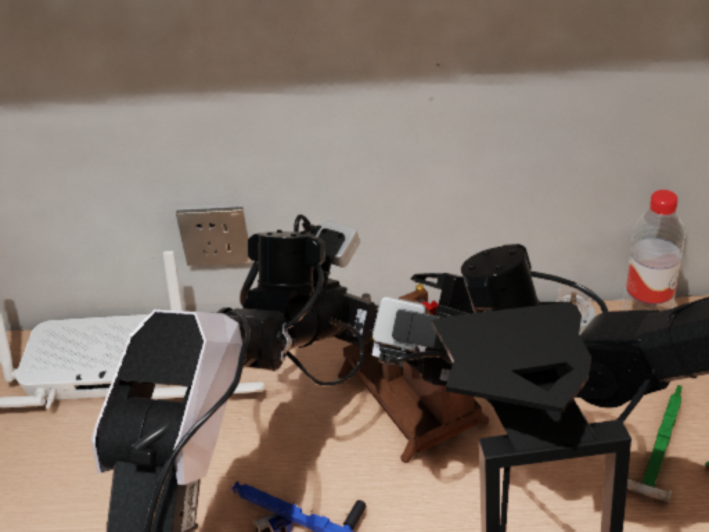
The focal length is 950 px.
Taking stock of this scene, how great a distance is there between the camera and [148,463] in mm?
713

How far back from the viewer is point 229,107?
3.702ft

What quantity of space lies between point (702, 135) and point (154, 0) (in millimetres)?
659

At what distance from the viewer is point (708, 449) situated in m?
1.097

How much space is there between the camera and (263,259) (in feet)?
3.180

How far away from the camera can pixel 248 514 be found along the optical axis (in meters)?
1.074

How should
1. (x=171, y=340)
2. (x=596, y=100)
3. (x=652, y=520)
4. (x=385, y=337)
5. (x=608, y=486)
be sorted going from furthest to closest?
(x=596, y=100), (x=652, y=520), (x=385, y=337), (x=171, y=340), (x=608, y=486)

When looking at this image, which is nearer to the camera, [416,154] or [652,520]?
[652,520]

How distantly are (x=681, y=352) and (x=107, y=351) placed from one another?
0.777 m

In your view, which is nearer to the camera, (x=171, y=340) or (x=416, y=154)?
(x=171, y=340)

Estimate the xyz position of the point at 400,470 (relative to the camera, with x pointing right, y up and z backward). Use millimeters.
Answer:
(54, -237, -1107)

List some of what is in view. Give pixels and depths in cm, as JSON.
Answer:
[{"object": "water bottle", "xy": [652, 272], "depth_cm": 117.0}, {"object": "blue grey slider", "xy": [263, 522], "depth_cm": 104.8}]

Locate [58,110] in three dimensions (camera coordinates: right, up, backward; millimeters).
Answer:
(-350, 185, -1132)

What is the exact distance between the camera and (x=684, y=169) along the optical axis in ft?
3.867

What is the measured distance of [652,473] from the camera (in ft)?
3.481

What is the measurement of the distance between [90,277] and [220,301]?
0.178 meters

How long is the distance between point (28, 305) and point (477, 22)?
2.369ft

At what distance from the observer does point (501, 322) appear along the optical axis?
59.8 cm
